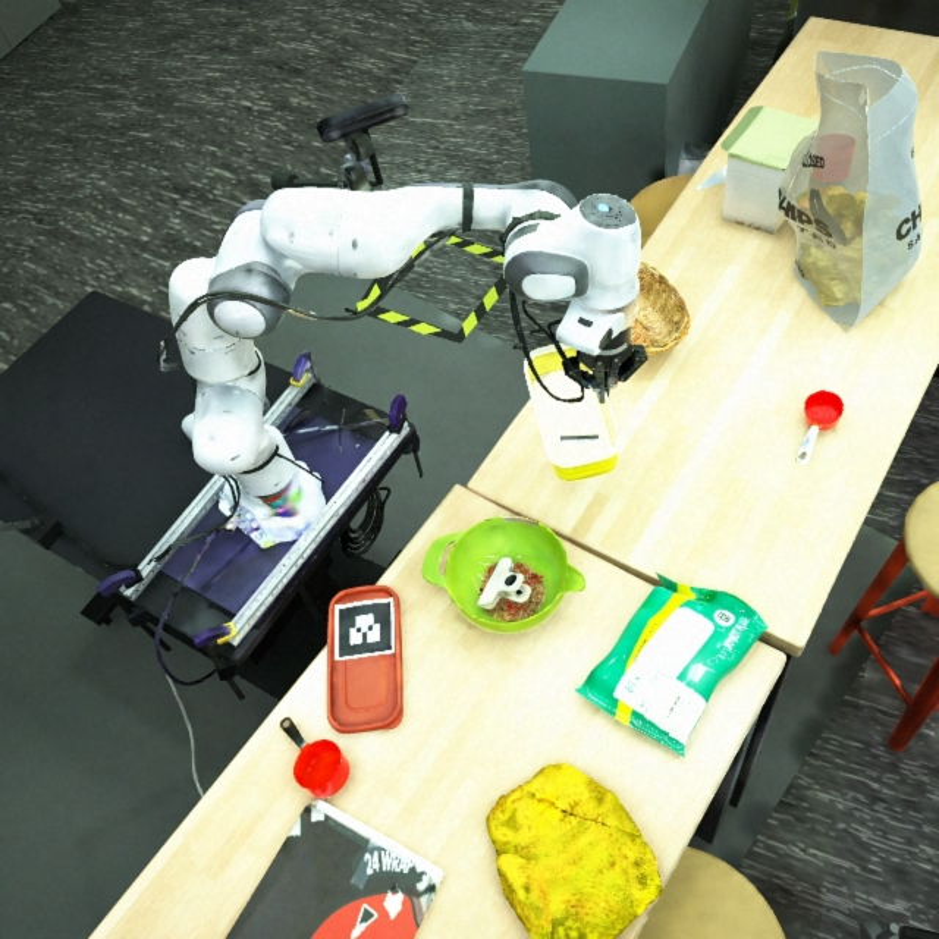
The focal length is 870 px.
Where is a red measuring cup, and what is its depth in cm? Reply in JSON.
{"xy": [816, 413], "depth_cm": 147.2}
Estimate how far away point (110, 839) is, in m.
2.245
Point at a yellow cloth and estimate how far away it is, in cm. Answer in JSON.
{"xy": [572, 820], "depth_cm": 114.8}
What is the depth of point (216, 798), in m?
1.260
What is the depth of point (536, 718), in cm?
125.9
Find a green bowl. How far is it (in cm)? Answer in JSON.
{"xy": [470, 570], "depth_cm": 138.3}
